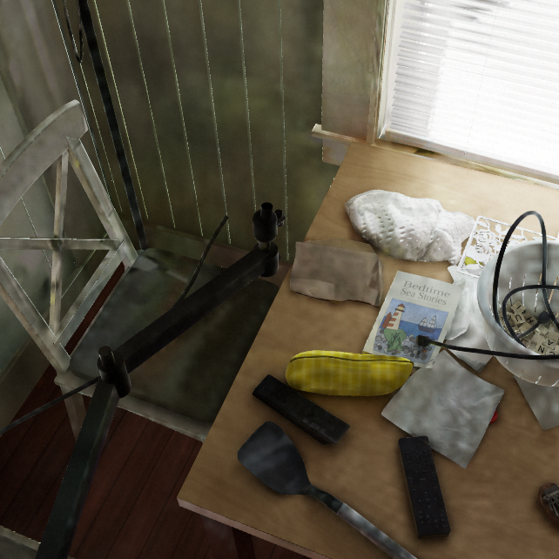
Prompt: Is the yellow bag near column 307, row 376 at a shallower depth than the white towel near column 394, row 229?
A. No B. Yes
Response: B

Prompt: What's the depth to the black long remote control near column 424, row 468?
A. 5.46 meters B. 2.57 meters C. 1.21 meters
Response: C

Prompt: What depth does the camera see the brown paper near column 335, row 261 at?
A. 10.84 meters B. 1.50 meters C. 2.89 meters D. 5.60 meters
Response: B

